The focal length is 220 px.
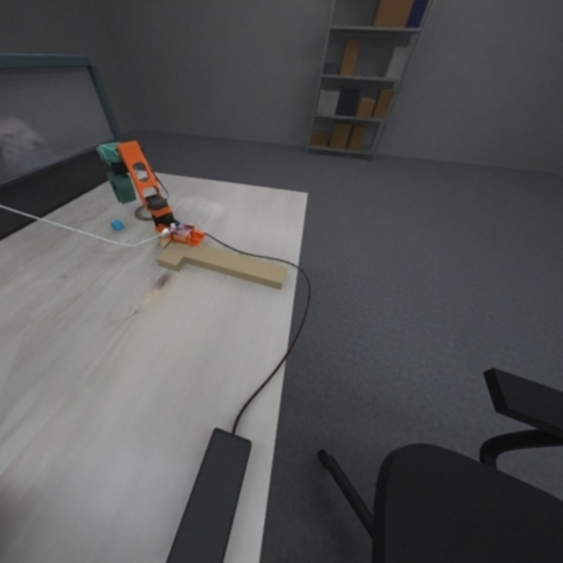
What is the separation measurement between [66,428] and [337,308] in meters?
1.277

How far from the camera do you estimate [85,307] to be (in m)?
0.378

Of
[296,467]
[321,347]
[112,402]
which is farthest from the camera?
[321,347]

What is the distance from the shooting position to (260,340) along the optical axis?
0.389 metres

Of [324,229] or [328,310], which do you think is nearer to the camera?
[328,310]

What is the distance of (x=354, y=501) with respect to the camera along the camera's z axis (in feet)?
2.500

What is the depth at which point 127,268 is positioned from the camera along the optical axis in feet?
1.487

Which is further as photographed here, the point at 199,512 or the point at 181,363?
the point at 181,363

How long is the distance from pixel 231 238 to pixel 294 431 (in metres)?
0.834

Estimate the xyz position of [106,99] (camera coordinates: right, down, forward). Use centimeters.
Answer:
(-61.6, -64.1, 63.2)

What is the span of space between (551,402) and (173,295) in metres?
0.691

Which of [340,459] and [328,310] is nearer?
[340,459]

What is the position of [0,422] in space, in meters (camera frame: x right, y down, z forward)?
(-0.375, 0.186, 0.258)

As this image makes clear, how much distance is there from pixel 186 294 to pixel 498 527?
73.6 centimetres

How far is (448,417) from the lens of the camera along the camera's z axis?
1080 millimetres

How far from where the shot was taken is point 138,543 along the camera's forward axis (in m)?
0.226

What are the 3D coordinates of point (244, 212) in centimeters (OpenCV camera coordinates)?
(-12.6, -22.8, 66.4)

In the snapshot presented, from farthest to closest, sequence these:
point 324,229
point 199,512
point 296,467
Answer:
1. point 324,229
2. point 296,467
3. point 199,512

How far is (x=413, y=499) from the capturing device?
49.2cm

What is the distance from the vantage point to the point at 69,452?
25.5cm

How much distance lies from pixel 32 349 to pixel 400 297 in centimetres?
167.0

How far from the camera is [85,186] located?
2.093ft

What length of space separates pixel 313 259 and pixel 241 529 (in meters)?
1.515
